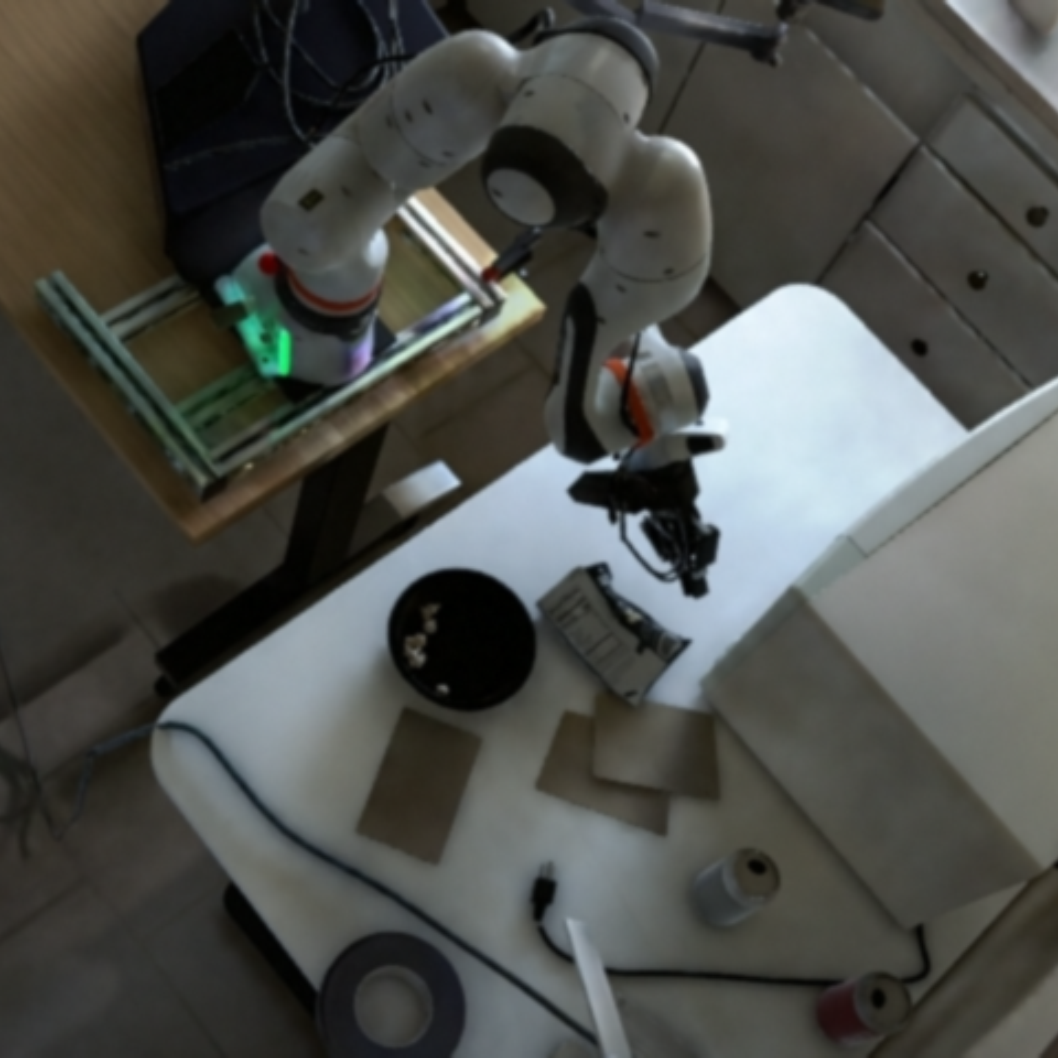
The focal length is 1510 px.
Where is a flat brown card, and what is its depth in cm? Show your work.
Position in the image: (640, 748)
Edges: (593, 733), (716, 758)
Apparent size = √((716 − 593)² + (758 − 733)²) = 126 px
Physical size ≈ 15.7 cm
Distance = focal length × physical size ÷ apparent size = 1510 × 15.7 ÷ 126 = 188.2 cm
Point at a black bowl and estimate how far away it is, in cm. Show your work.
Position in the image: (477, 622)
Edges: (388, 640), (535, 640)
Apparent size = 535 − 388 = 147 px
Physical size ≈ 17.8 cm
Distance = focal length × physical size ÷ apparent size = 1510 × 17.8 ÷ 147 = 182.8 cm
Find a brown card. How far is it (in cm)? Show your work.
Position in the image: (426, 752)
Edges: (396, 848), (444, 723)
Apparent size = √((444 − 396)² + (848 − 723)²) = 134 px
Physical size ≈ 16.1 cm
Distance = focal length × physical size ÷ apparent size = 1510 × 16.1 ÷ 134 = 181.4 cm
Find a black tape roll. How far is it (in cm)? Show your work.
Position in the image: (437, 1003)
Edges: (317, 995), (464, 995)
Apparent size = 464 − 317 = 147 px
Physical size ≈ 15.8 cm
Distance = focal length × physical size ÷ apparent size = 1510 × 15.8 ÷ 147 = 162.3 cm
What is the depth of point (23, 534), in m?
2.617
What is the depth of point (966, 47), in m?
2.249
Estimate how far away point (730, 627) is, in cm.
192.6
